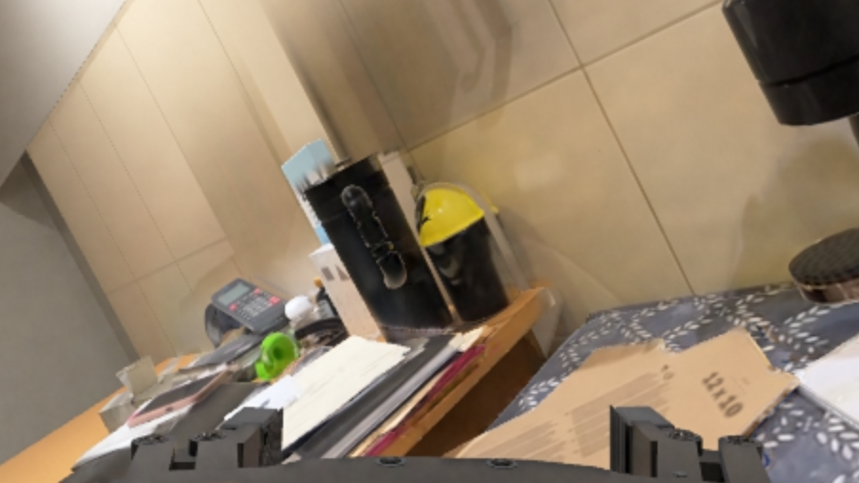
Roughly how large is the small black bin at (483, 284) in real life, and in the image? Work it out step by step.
Real size ≈ 10.5 cm
Opposite edges: (455, 234), (495, 313)
Apparent size = √((495 − 455)² + (313 − 234)²) = 89 px
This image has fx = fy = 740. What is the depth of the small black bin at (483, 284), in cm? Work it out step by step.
Distance from the camera = focal length × real size ÷ apparent size = 740 × 10.5 ÷ 89 = 87.3 cm
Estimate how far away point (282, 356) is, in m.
1.142
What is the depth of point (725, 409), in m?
0.566
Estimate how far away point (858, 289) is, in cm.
54.4
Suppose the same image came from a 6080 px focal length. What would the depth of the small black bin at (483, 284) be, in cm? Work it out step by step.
Distance from the camera = focal length × real size ÷ apparent size = 6080 × 10.5 ÷ 89 = 717.3 cm
